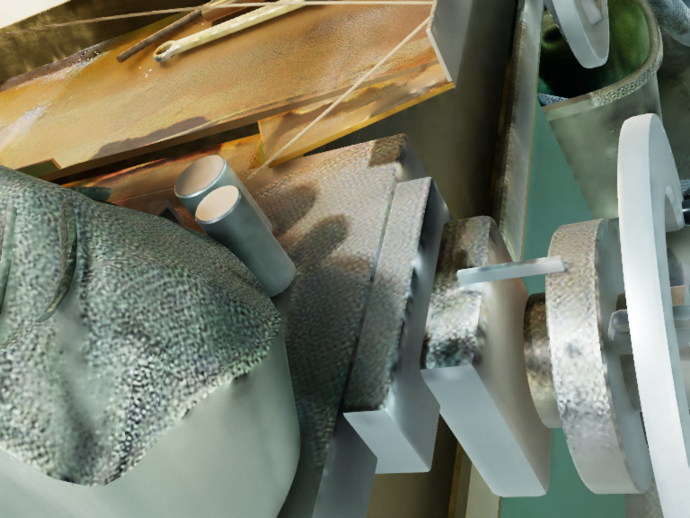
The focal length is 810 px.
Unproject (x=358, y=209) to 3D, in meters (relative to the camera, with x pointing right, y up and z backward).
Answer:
(0.005, 0.019, -0.316)

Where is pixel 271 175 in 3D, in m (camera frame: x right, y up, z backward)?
(-0.033, 0.037, -0.361)

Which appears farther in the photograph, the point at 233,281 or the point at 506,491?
the point at 506,491

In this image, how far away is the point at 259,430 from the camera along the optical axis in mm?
216

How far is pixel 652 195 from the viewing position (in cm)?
23.7

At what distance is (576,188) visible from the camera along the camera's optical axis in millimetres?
1048

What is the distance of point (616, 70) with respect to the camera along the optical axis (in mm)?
1334

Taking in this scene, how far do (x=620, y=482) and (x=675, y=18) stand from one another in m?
1.264

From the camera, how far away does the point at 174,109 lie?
0.431m

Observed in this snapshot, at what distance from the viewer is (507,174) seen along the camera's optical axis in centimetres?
62.1

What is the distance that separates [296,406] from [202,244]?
60 millimetres

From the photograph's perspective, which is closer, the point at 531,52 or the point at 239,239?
the point at 239,239

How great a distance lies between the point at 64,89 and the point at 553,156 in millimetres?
624

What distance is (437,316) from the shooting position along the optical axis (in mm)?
285

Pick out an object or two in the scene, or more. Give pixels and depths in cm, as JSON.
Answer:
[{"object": "combination wrench", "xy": [239, 23], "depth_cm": 45.8}]

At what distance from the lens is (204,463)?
0.204 m

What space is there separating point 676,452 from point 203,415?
0.126m

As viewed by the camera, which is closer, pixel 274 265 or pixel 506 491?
pixel 274 265
